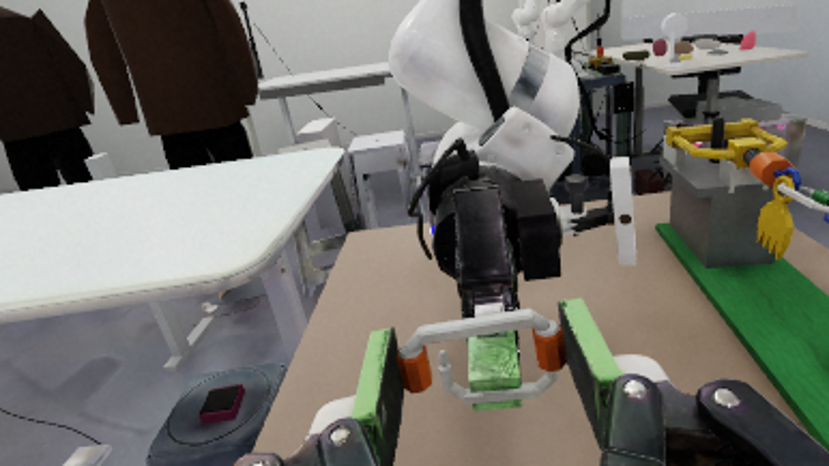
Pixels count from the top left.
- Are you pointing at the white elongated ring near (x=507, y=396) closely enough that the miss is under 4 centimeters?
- no
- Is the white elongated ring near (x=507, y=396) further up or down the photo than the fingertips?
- down
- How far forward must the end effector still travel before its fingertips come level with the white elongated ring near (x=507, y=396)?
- roughly 2.2 centimeters
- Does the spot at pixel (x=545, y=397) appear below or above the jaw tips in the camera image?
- below
